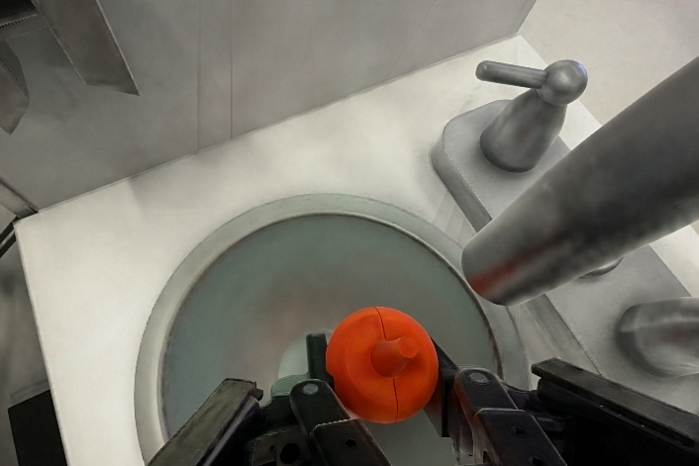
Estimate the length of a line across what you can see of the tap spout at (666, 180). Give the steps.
Actual size: about 1.9 cm
Opposite edges: (620, 111), (694, 221)
Size in the image = sqrt((694 - 620)^2 + (221 - 111)^2) = 133 px
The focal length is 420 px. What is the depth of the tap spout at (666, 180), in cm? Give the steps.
Distance from the camera = focal length * actual size / size in the image = 420 * 1.9 / 133 = 6.0 cm
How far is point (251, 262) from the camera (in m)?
0.221
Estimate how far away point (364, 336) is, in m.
0.127
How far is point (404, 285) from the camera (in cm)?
22.6
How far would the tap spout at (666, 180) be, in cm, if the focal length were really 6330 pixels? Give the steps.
Distance from the camera = focal length * actual size / size in the image = 6330 * 1.9 / 133 = 90.4 cm
